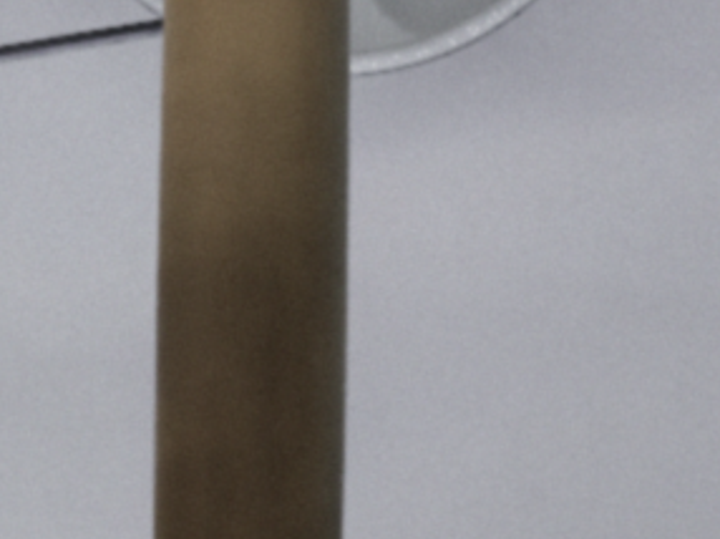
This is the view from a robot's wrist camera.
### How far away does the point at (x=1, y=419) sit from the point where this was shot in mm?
339

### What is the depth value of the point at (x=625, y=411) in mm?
336

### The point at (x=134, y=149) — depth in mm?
317

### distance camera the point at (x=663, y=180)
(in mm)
317

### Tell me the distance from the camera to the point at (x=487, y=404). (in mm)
336

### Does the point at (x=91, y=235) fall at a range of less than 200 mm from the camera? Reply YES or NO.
NO.

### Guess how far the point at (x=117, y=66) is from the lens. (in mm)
311

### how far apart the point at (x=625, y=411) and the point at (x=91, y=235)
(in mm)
124

